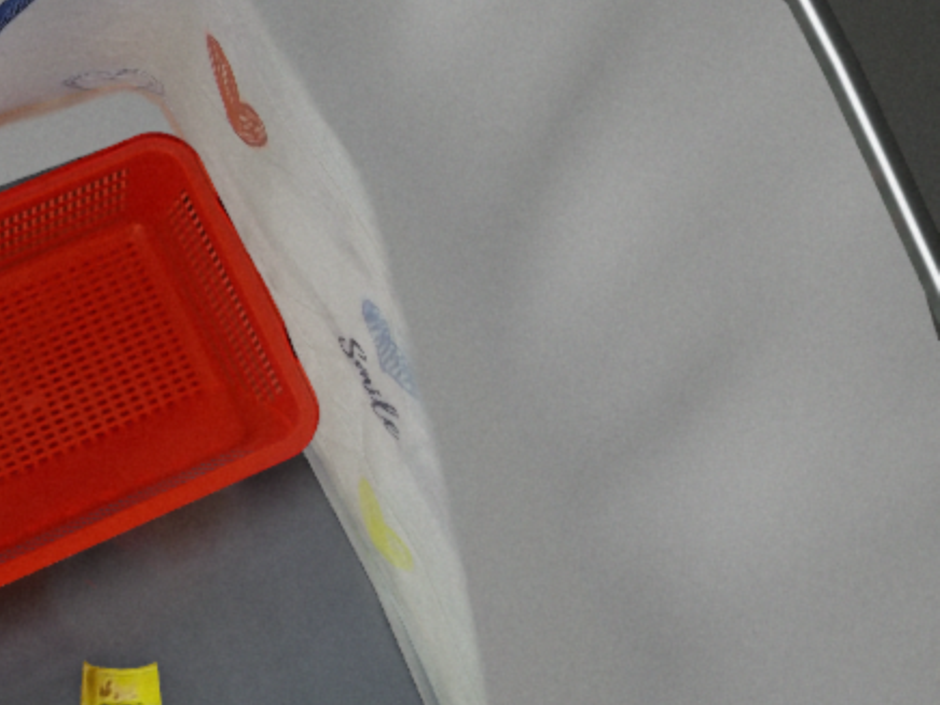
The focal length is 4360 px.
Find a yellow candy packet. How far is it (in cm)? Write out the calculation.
Pixel: (141, 690)
Edge pixels: (81, 685), (159, 685)
Apparent size = 159 − 81 = 78 px
Physical size ≈ 5.6 cm
Distance = focal length × physical size / apparent size = 4360 × 5.6 / 78 = 313.0 cm
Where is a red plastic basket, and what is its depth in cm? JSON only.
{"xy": [74, 341], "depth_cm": 317.1}
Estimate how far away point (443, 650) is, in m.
3.09
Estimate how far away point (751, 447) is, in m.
2.28
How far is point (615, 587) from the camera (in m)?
2.63
